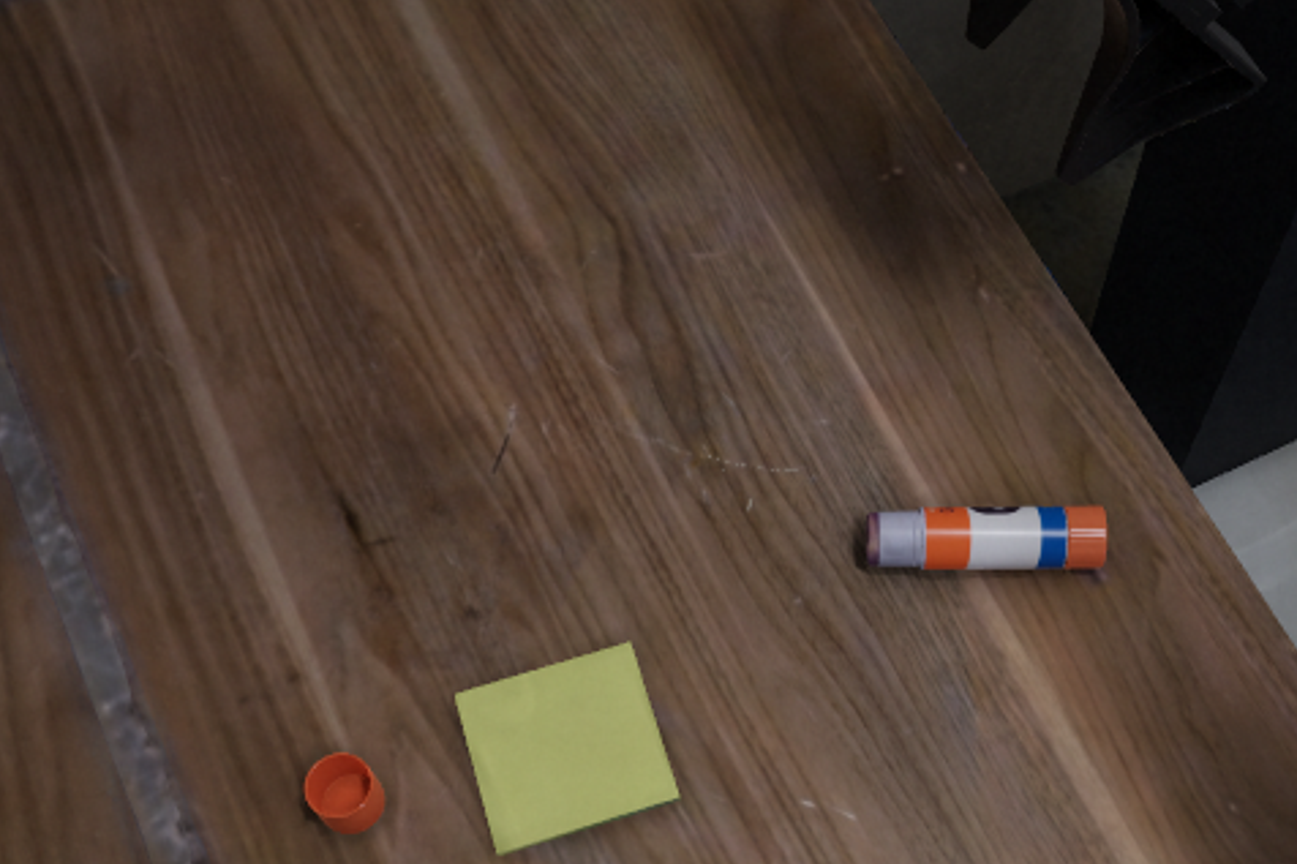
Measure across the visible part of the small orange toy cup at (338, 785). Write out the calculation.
Real size ≈ 3.4 cm
Edge pixels: (316, 763), (375, 822)
Size in the image = √((375 − 316)² + (822 − 763)²) = 83 px
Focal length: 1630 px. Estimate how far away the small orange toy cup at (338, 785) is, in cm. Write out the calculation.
Distance = focal length × real size / size in the image = 1630 × 3.4 / 83 = 66.8 cm
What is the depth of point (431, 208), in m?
0.81
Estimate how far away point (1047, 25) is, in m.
1.65
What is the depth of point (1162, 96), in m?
0.59
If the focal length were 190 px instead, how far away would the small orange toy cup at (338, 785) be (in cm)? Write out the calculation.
Distance = focal length × real size / size in the image = 190 × 3.4 / 83 = 7.8 cm
